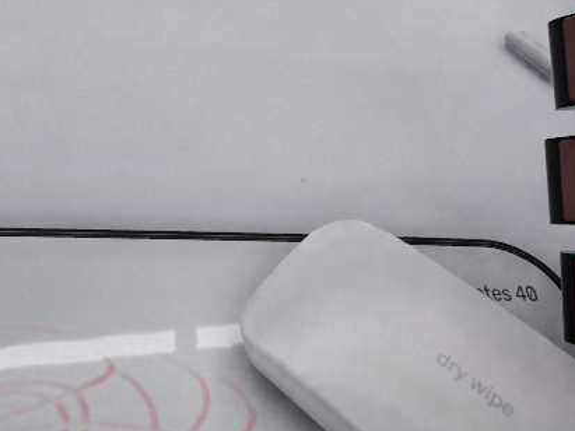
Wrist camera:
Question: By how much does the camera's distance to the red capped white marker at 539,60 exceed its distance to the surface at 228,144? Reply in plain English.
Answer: The red capped white marker at 539,60 is 0.049 meters farther back.

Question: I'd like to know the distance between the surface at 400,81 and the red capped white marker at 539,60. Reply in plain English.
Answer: Straight line: 0.074 meters.

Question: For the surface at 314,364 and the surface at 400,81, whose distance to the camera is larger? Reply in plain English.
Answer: That's the surface at 400,81.

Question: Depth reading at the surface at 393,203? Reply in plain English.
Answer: 0.227 meters.

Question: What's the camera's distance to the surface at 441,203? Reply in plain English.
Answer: 0.230 meters from the camera.

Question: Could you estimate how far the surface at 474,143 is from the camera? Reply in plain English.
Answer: The surface at 474,143 sits about 0.252 meters away.

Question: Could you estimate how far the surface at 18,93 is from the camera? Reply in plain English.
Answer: 0.232 meters from the camera.

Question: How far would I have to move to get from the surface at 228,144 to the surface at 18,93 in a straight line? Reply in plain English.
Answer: 0.091 meters or so.

